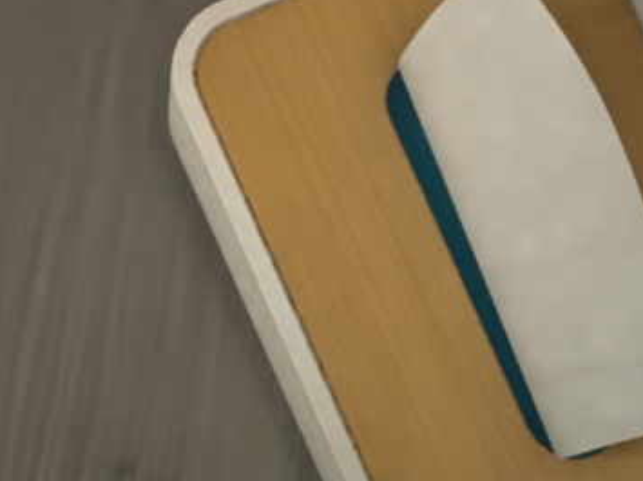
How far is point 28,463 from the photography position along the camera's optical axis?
187.3cm

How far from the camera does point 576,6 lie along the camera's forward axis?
1.845m

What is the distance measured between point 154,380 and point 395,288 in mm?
85

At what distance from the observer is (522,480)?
1.821 meters

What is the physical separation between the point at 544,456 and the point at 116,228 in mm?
142

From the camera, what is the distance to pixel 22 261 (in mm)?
1883

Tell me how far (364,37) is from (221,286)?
0.088m

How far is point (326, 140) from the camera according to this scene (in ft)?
6.020

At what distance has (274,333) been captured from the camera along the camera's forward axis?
183.6 cm

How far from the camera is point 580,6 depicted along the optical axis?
1.845 m

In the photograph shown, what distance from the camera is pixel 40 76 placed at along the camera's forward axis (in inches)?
74.54

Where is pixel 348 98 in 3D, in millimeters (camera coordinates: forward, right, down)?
(1837, 7, -37)

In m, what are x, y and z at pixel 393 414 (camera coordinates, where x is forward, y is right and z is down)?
(1.822, 0.019, 0.045)

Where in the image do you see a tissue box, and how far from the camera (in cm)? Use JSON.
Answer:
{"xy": [232, 230], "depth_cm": 183.1}

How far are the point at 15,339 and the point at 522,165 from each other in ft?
0.513
